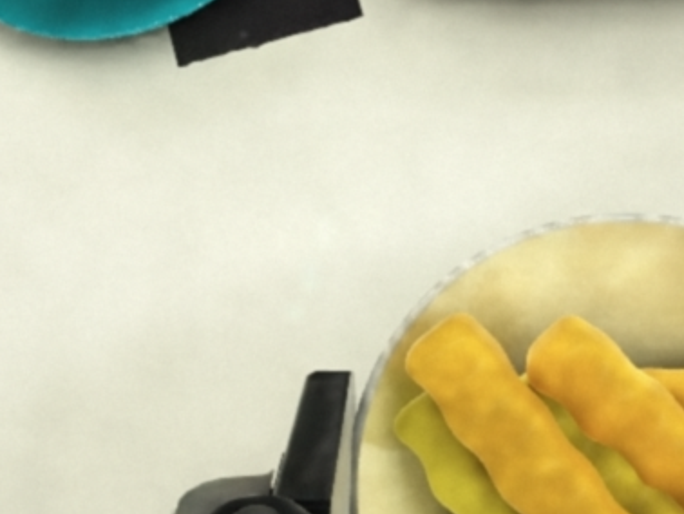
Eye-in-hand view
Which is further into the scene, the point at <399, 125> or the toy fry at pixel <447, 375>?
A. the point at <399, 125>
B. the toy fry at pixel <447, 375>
A. the point at <399, 125>

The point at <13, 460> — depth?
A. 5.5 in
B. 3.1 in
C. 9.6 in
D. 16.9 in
C. 9.6 in

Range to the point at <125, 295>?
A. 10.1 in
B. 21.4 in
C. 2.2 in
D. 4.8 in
A. 10.1 in

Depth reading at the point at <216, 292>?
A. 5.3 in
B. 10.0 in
B. 10.0 in

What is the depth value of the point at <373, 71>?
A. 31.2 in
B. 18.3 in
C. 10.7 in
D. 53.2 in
C. 10.7 in

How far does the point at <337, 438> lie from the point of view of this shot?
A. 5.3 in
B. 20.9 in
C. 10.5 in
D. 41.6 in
A. 5.3 in

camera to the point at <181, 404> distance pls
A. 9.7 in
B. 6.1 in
A. 9.7 in

